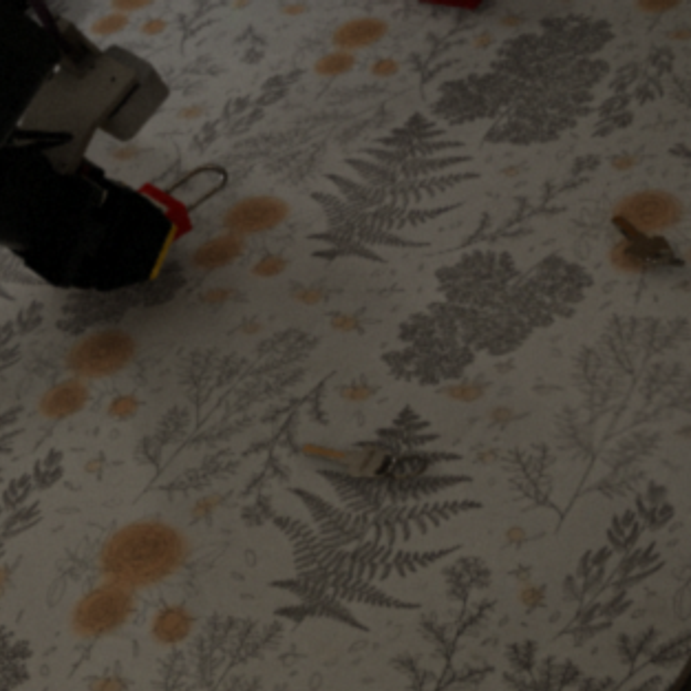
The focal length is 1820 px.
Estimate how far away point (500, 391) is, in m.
0.968
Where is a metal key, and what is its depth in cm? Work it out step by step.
Pixel: (369, 464)
Edges: (325, 461), (426, 461)
Apparent size = 426 - 325 = 101 px
Physical size: about 5.3 cm
Depth = focal length * physical size / apparent size = 1820 * 5.3 / 101 = 95.5 cm
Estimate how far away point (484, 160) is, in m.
1.132
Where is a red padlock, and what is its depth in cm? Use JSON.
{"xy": [162, 197], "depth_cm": 109.9}
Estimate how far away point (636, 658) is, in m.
0.814
